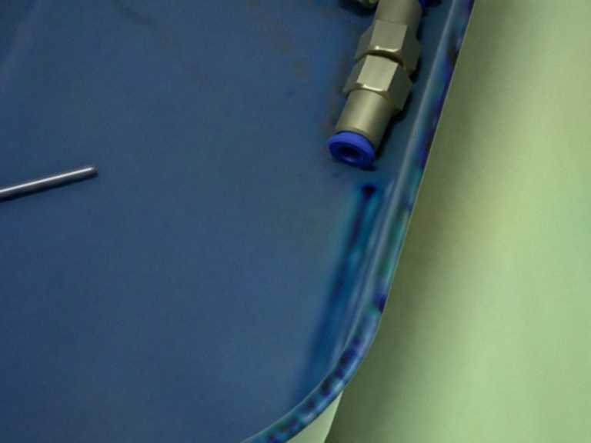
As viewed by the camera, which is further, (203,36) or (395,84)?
(203,36)

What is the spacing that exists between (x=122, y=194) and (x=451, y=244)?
0.086 m

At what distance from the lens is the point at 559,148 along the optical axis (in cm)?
42.2

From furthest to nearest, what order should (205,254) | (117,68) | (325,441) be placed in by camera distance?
1. (117,68)
2. (205,254)
3. (325,441)

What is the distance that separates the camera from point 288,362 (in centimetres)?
38.8

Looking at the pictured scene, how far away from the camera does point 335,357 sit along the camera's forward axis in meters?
0.383

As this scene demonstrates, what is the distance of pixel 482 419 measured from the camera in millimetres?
381

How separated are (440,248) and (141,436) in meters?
0.090

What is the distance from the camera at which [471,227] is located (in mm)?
410

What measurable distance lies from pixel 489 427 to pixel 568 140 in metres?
0.087

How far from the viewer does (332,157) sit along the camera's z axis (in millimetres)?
419

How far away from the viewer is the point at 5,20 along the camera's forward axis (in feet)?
1.465

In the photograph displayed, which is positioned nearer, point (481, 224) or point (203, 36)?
point (481, 224)

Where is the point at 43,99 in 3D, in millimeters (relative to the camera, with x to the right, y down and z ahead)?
(-68, -33, 432)

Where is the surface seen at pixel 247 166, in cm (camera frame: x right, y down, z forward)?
(-1.3, -1.4, 41.8)

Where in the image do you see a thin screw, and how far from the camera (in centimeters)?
(91, 171), 41.6 centimeters

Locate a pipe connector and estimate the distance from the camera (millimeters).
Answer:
[375, 97], 413 millimeters

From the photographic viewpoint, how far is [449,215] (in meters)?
0.412

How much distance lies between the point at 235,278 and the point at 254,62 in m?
0.068
